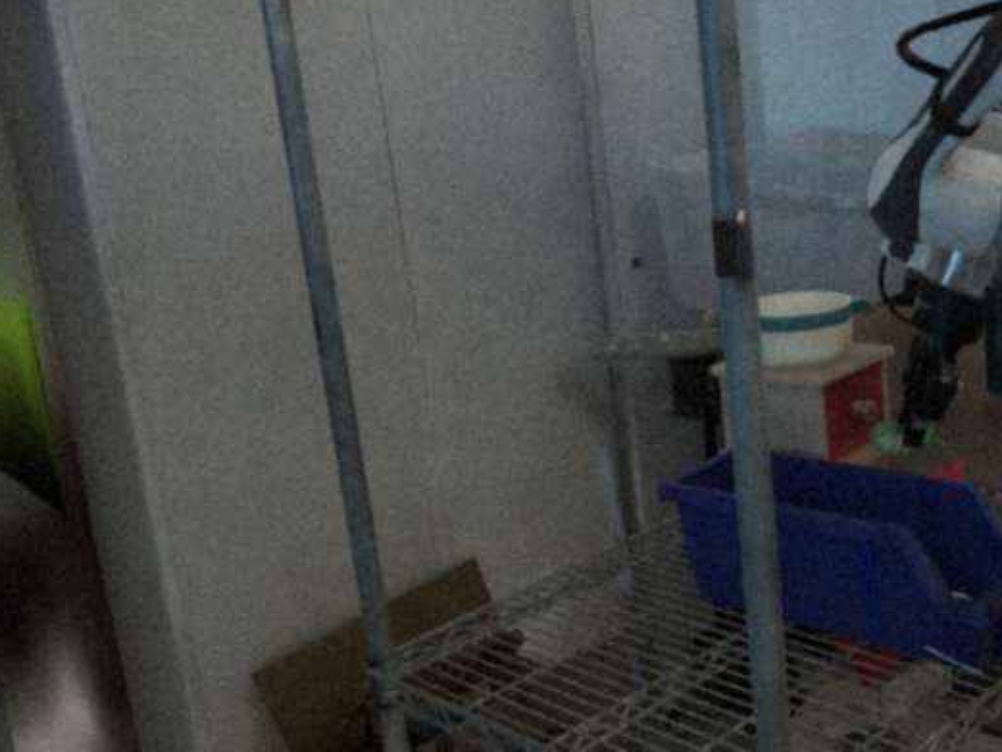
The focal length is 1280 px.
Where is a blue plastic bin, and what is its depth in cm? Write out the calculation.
Pixel: (931, 535)
Edges: (886, 647), (915, 473)
Size in the image = sqrt((915 - 886)^2 + (647 - 473)^2) = 176 px
Real size ≈ 17.6 cm
Depth = focal length * real size / size in the image = 1280 * 17.6 / 176 = 128.0 cm
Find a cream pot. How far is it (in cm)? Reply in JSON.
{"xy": [785, 333], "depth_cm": 137.1}
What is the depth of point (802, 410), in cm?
136.7
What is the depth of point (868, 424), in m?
1.424
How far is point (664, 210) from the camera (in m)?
2.254
